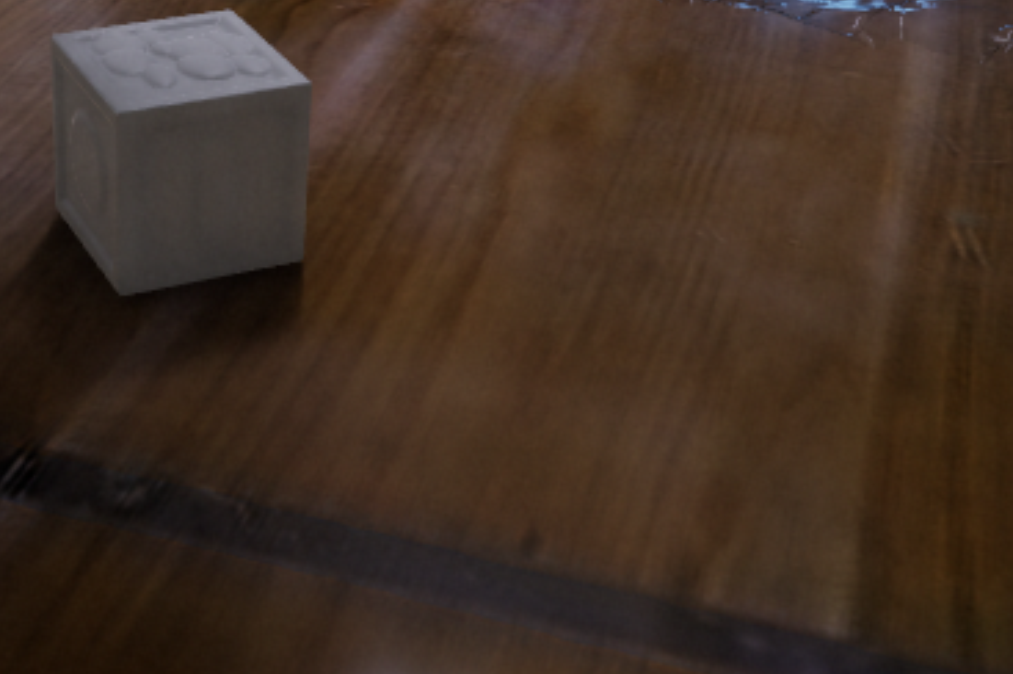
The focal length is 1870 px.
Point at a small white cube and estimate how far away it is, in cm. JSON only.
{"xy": [216, 117], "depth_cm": 47.5}
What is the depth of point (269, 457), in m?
0.43
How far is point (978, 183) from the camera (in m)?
0.56
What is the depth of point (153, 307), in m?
0.49
